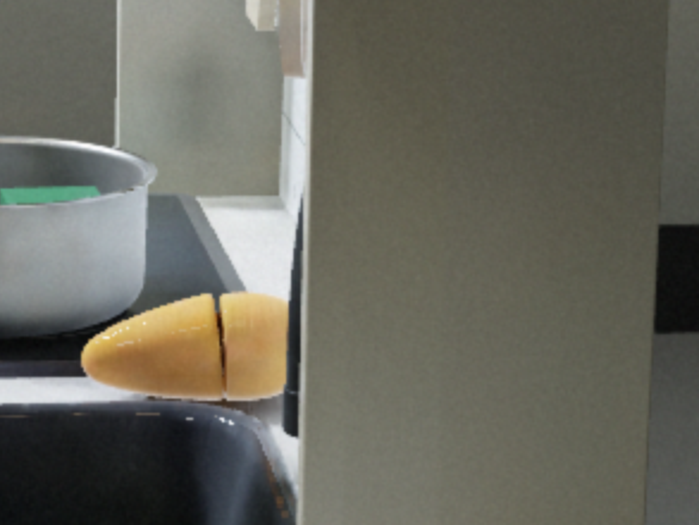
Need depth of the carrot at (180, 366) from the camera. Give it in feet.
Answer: roughly 4.5 feet
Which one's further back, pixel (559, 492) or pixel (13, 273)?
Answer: pixel (13, 273)
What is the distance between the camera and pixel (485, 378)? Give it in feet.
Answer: roughly 3.6 feet
